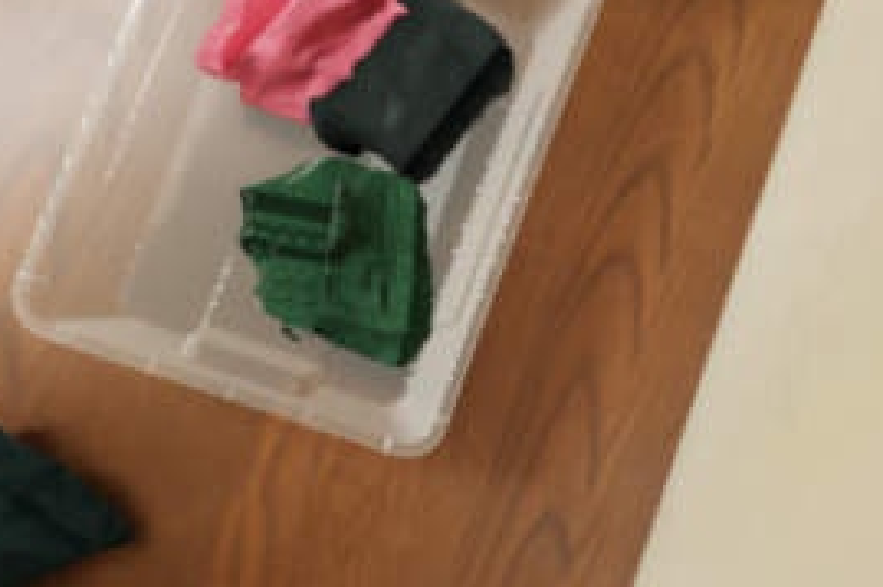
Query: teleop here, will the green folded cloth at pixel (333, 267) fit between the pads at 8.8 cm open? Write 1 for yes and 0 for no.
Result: 0
